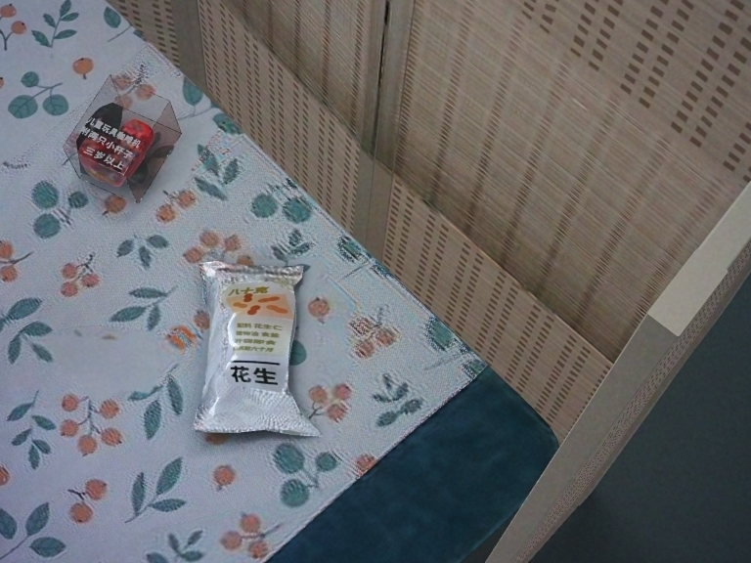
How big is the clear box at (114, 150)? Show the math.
Physical size ≈ 13.3 cm
Opposite edges: (94, 185), (151, 92)
Apparent size = √((151 - 94)² + (185 - 92)²) = 109 px
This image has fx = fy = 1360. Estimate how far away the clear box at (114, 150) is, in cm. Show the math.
Distance = focal length × physical size / apparent size = 1360 × 13.3 / 109 = 165.9 cm
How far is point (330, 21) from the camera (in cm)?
178.9
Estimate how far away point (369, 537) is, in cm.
146.6
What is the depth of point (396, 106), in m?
1.770
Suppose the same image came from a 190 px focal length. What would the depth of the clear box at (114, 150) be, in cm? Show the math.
Distance = focal length × physical size / apparent size = 190 × 13.3 / 109 = 23.2 cm
